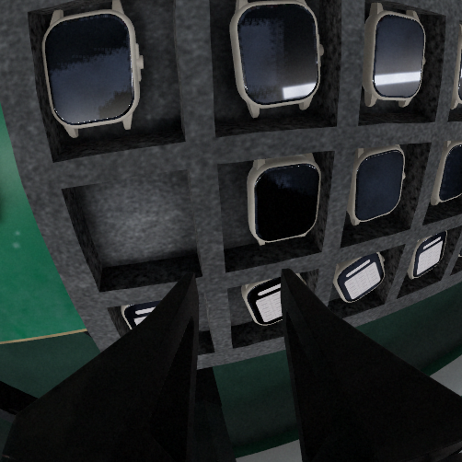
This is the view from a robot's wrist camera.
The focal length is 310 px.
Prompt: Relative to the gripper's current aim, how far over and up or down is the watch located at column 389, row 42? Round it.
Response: To aim the arm at the watch located at column 389, row 42, jog it 8 centimeters to the right and 8 centimeters up.

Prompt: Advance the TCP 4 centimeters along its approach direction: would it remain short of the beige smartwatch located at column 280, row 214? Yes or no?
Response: Yes.

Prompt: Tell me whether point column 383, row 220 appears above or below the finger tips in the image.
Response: Point column 383, row 220 appears above the finger tips in the image.

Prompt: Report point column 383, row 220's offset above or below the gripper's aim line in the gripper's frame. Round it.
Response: For the arm to point straight at point column 383, row 220, its up/down shift in the gripper's frame is 3 centimeters down.

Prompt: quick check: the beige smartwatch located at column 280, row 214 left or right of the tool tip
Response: In the photo, the beige smartwatch located at column 280, row 214 is found to the right of the gripper.

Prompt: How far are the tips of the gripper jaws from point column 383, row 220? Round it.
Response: Distance from the fingertips to point column 383, row 220: 13 centimeters.

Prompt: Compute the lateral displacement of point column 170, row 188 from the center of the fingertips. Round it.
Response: The TCP must translate sideways to align with point column 170, row 188, by 3 centimeters to the left.

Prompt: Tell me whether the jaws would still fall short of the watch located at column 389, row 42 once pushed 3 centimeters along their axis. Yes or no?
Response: Yes.

